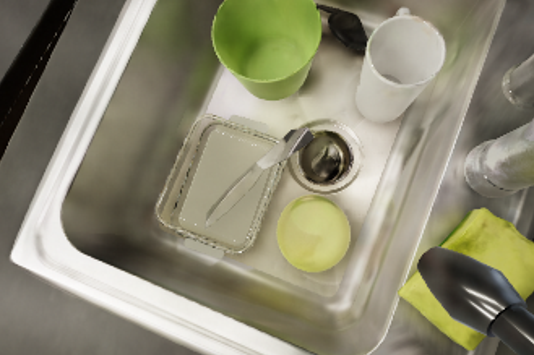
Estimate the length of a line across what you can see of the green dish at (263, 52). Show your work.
Actual size: about 14.2 cm
Edges: (212, 42), (319, 42)
Size in pixels = 319 - 212 = 107 px
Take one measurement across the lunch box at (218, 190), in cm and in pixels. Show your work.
Actual size: about 17.7 cm
Edges: (198, 239), (246, 126)
Size in pixels = sqrt((246 - 198)^2 + (239 - 126)^2) = 123 px
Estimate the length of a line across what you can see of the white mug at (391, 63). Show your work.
Actual size: about 8.6 cm
Edges: (367, 42), (421, 90)
Size in pixels = sqrt((421 - 367)^2 + (90 - 42)^2) = 72 px
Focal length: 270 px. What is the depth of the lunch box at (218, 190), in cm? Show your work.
Depth = focal length * actual size / size in pixels = 270 * 17.7 / 123 = 38.9 cm
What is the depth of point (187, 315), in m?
0.271
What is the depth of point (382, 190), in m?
0.401
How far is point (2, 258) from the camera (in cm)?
29.0
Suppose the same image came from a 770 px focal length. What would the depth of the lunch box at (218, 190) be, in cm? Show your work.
Depth = focal length * actual size / size in pixels = 770 * 17.7 / 123 = 110.8 cm
